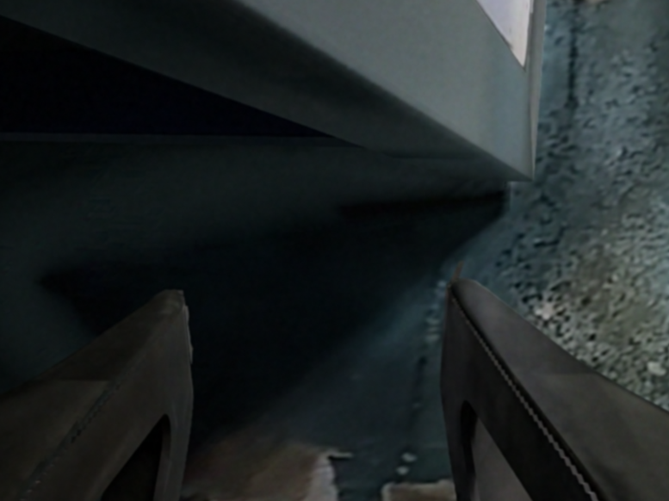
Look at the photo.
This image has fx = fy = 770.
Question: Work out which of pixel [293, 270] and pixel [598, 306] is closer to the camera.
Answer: Pixel [598, 306]

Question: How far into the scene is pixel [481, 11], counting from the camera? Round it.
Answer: 0.18 m

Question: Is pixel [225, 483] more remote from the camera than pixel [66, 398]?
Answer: Yes

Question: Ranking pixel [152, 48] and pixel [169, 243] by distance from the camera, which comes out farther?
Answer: Pixel [169, 243]

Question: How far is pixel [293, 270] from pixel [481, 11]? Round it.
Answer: 0.16 m

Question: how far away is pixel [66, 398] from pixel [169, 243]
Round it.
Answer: 0.28 m

